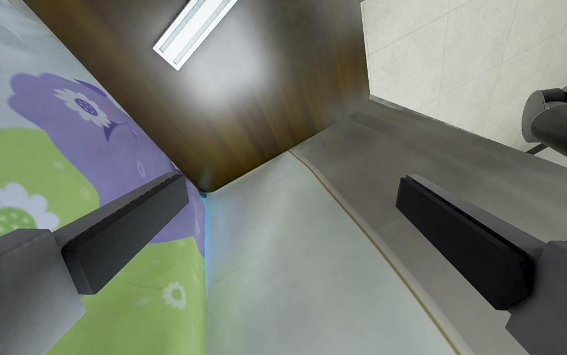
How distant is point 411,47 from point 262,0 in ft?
4.666

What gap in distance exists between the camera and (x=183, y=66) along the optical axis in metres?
0.493

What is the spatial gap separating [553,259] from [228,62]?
1.939ft

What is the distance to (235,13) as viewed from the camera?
0.470 metres

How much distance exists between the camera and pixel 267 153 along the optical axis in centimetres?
68.9

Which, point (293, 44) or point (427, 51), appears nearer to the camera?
point (293, 44)

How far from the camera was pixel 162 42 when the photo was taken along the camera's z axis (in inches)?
17.14

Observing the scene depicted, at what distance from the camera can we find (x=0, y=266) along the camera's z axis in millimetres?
33

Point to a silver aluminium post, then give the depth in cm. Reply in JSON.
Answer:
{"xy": [173, 42], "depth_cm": 44.1}

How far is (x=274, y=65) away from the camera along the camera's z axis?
552 millimetres

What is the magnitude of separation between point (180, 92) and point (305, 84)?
333 millimetres

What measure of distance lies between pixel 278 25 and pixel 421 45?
145.6 cm

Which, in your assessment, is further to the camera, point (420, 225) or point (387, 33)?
point (387, 33)

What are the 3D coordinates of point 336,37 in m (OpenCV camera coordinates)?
(0.142, -0.369, 0.564)

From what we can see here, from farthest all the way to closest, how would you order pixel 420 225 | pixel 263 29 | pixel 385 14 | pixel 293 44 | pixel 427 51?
pixel 427 51, pixel 385 14, pixel 293 44, pixel 263 29, pixel 420 225

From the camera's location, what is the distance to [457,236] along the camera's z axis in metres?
0.052

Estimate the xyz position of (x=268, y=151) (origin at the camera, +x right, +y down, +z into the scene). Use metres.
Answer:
(-0.049, -0.083, 0.687)

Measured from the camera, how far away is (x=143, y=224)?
0.060 m
